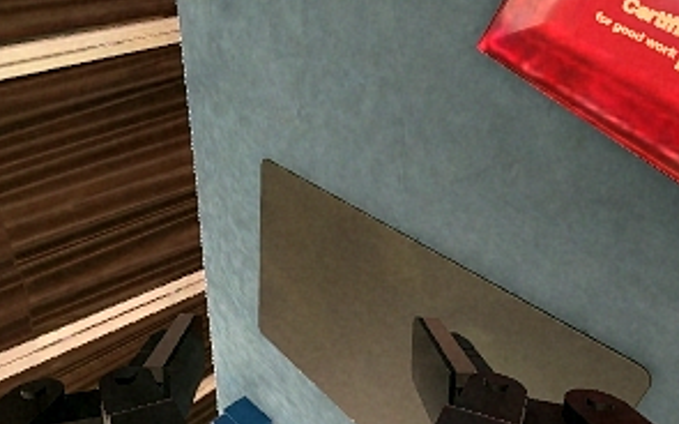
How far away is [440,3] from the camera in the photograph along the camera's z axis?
0.265 metres

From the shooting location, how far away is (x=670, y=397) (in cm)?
24.6

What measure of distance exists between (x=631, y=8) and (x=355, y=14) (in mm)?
153

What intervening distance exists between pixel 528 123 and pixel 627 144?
4.5cm

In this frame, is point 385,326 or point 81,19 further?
point 81,19

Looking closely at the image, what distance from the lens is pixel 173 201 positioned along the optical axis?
35.37 inches

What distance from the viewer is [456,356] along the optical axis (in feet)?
0.403

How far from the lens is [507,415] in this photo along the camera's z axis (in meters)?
0.096

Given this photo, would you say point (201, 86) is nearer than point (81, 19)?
Yes

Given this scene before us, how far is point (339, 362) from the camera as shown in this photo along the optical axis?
433 millimetres

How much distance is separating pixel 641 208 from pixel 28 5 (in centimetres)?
74.9

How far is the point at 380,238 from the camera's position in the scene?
1.134 ft

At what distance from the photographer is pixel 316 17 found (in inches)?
12.94

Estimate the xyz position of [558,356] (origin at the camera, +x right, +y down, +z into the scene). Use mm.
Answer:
(118, 81, 277)

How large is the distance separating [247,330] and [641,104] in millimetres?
462

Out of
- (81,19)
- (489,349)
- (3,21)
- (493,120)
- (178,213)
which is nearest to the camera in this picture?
(493,120)

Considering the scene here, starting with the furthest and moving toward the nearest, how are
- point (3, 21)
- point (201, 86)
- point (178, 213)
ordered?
point (178, 213)
point (3, 21)
point (201, 86)

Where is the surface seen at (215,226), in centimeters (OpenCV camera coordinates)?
(-15.0, 1.8, 53.7)

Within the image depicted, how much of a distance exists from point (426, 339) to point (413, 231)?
0.639ft

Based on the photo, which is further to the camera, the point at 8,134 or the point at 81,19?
the point at 81,19

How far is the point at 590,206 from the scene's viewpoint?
24.5 cm

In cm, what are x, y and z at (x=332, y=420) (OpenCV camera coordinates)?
(-1.1, 21.6, 48.0)

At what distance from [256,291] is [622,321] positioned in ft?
1.155
